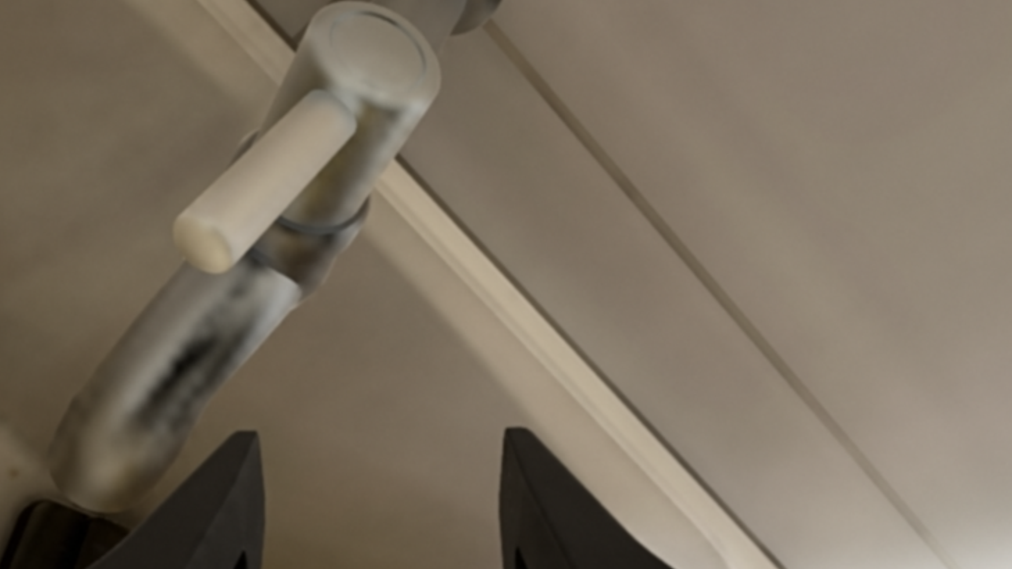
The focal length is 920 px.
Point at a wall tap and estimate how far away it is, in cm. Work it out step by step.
Location: (154, 412)
Endpoints: (155, 293), (242, 364)
Size in the image = sqrt((242 - 155)^2 + (364 - 293)^2) = 112 px
True size: about 2.0 cm
Distance from the camera = focal length * true size / size in the image = 920 * 2.0 / 112 = 16.4 cm
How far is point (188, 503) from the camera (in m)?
0.091
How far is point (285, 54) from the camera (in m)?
0.301
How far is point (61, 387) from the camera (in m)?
0.436
